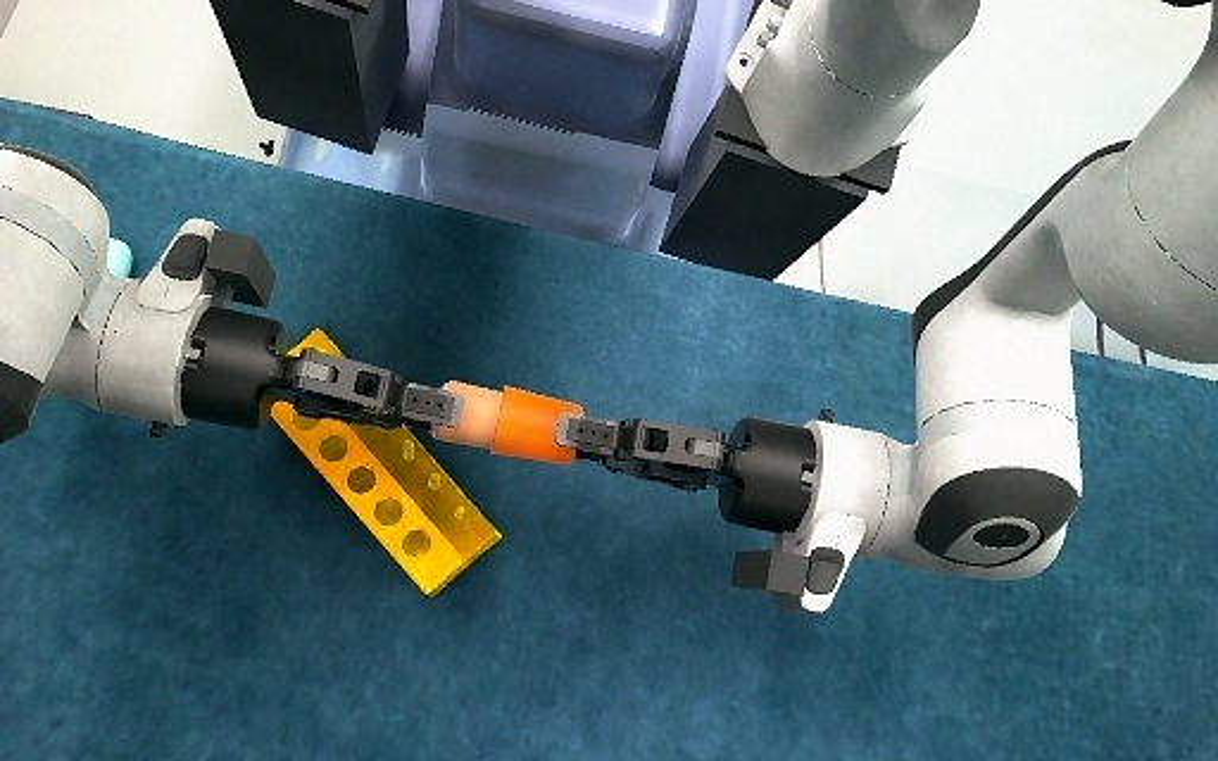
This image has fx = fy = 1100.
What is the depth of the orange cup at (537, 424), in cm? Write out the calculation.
Physical span ~ 4.3 cm
Endpoints: (531, 458), (544, 395)
Apparent span = sqrt((544 - 531)**2 + (458 - 395)**2) = 64 px
Distance = focal length * physical span / apparent span = 1100 * 4.3 / 64 = 73.9 cm
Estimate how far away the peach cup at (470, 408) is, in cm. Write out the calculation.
Physical span ~ 3.8 cm
Endpoints: (462, 444), (476, 387)
Apparent span = sqrt((476 - 462)**2 + (444 - 387)**2) = 59 px
Distance = focal length * physical span / apparent span = 1100 * 3.8 / 59 = 70.8 cm
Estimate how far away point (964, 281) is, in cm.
70.0
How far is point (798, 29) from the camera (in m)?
0.920
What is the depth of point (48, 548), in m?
0.869
